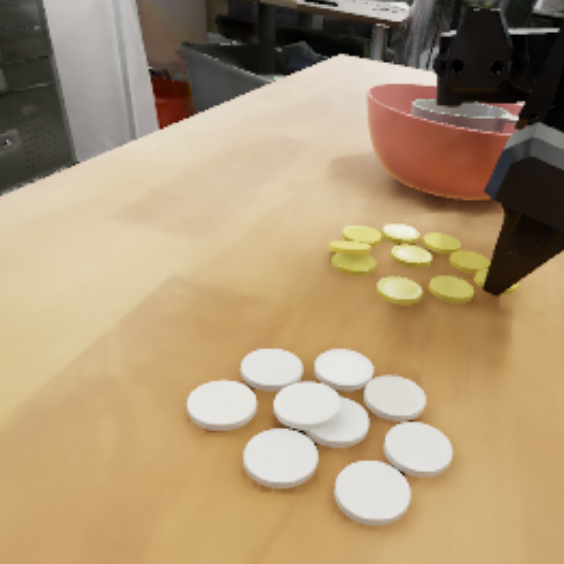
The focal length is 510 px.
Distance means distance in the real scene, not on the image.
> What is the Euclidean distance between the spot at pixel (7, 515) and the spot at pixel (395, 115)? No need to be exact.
Approximately 38 cm.
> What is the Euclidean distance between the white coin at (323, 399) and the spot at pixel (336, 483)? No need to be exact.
Approximately 4 cm.
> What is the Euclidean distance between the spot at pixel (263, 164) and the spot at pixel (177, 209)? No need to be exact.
Approximately 13 cm.
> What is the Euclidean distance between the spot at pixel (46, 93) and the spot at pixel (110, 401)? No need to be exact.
Approximately 199 cm.
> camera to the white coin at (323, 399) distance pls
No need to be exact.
Approximately 21 cm.
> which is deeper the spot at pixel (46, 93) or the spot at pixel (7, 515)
The spot at pixel (46, 93).
